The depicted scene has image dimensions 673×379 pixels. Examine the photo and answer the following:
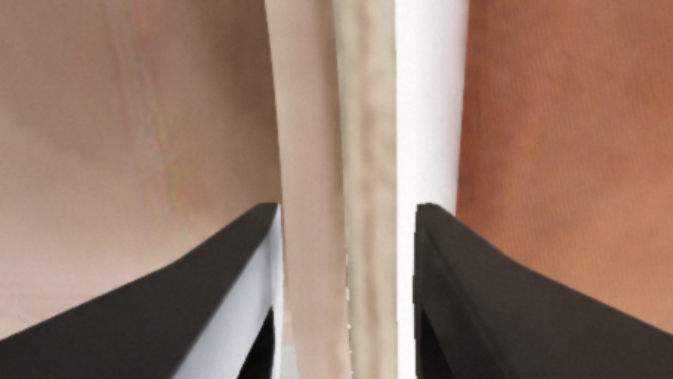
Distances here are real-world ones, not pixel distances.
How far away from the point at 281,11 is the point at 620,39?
0.589ft

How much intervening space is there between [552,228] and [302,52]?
200 mm

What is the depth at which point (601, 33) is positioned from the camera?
0.307m

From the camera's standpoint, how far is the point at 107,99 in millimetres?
308

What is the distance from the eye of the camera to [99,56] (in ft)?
0.994

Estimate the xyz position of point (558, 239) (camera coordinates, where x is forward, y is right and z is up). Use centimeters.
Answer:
(33.3, 7.0, -1.6)

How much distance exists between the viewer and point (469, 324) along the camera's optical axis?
87 millimetres

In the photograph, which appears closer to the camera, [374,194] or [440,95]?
[374,194]

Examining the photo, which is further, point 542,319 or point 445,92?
point 445,92

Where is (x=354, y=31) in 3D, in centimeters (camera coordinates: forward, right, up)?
(14.3, 0.2, 2.1)

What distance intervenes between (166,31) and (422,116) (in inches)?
5.43

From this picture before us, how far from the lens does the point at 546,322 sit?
0.081 meters

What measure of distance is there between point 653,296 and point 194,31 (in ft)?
0.511

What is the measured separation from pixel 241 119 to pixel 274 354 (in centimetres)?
21.6

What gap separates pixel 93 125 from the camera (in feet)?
1.008

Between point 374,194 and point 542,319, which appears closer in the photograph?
point 542,319

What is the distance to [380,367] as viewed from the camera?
188 mm

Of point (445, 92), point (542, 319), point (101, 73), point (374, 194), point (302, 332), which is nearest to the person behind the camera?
point (542, 319)

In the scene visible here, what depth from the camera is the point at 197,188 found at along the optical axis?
0.332 metres

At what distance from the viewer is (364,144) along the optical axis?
0.156 m

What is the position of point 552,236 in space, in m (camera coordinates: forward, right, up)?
(0.335, 0.069, -0.015)

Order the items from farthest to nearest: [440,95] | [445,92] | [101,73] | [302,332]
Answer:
[101,73] → [445,92] → [440,95] → [302,332]

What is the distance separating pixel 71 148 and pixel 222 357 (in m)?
0.228
